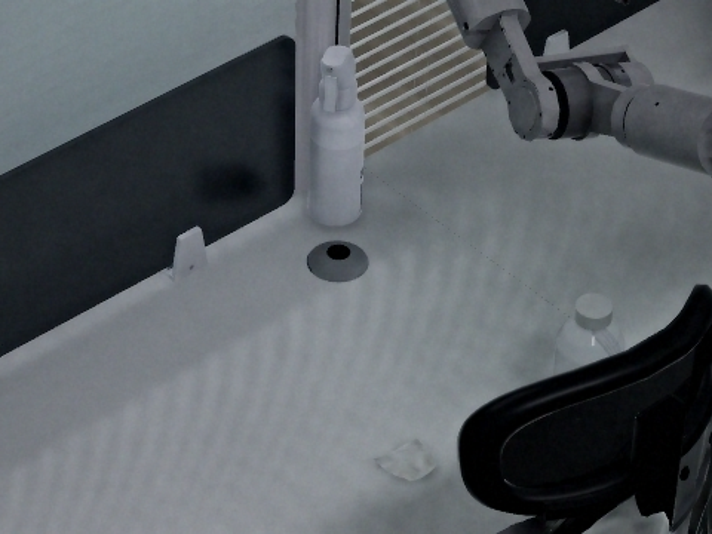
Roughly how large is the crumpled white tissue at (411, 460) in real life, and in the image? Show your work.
Physical size ≈ 4.8 cm
Edges: (388, 472), (429, 452)
Apparent size = √((429 − 388)² + (472 − 452)²) = 46 px
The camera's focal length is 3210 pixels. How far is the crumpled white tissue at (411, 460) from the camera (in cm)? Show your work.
Depth = focal length × physical size ÷ apparent size = 3210 × 4.8 ÷ 46 = 335.0 cm
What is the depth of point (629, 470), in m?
2.985
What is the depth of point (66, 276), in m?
3.464
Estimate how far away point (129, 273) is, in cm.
353.8
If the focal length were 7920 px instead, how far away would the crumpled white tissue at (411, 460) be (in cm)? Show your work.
Depth = focal length × physical size ÷ apparent size = 7920 × 4.8 ÷ 46 = 826.4 cm
